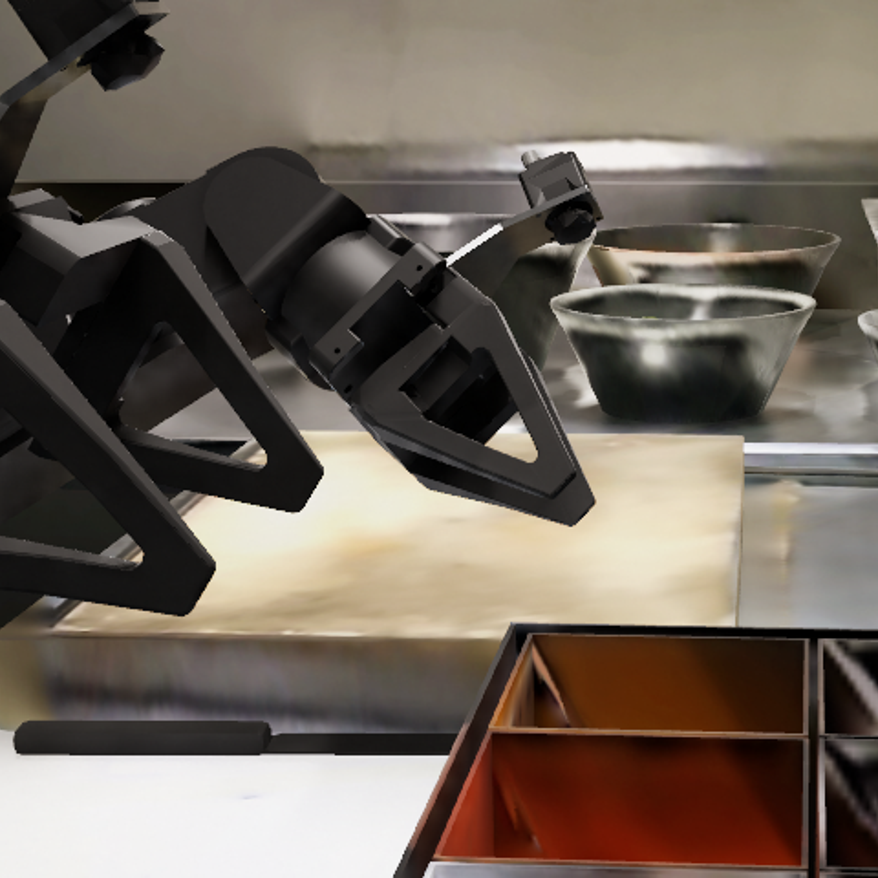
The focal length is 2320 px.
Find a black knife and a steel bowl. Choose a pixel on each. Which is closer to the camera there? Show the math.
Black knife: at (132, 741), depth ~ 96.7 cm
Steel bowl: at (712, 352), depth ~ 166.3 cm
Comparison: 96.7 < 166.3
Answer: black knife
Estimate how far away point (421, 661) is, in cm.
99.4
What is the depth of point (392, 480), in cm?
130.8
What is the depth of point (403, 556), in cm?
113.7
